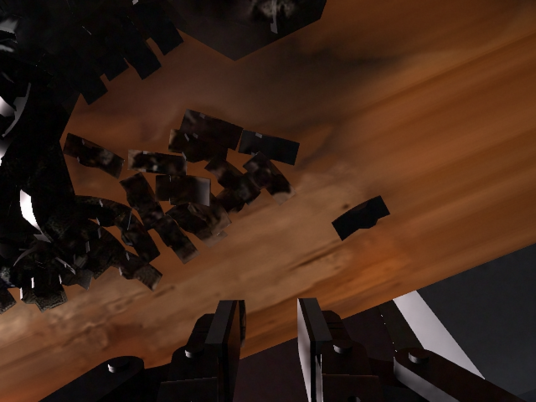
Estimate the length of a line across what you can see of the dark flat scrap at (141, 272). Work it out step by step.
Real span ≈ 3.0 cm
Opposite edges: (110, 256), (159, 282)
Span in the image = √((159 - 110)² + (282 - 256)²) = 55 px
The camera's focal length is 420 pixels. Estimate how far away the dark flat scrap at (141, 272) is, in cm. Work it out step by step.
Distance = focal length · real span / span in the image = 420 · 3.0 / 55 = 22.9 cm
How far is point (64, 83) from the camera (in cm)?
20.7
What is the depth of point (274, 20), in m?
0.20
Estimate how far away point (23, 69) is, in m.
0.19
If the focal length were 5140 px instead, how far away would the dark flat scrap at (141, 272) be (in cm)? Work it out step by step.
Distance = focal length · real span / span in the image = 5140 · 3.0 / 55 = 280.4 cm
